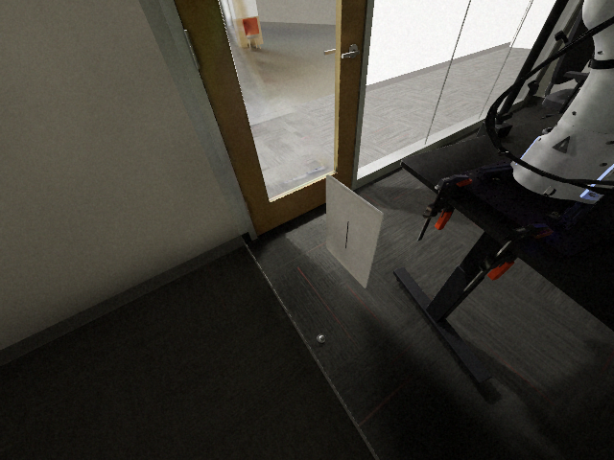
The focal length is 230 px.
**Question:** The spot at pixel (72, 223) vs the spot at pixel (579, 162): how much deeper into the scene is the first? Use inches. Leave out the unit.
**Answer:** 22.1

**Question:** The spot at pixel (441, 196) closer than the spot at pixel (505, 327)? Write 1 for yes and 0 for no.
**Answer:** 1

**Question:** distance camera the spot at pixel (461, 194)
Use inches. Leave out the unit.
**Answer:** 23.8

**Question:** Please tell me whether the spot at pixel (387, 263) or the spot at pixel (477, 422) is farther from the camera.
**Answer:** spot at pixel (387, 263)

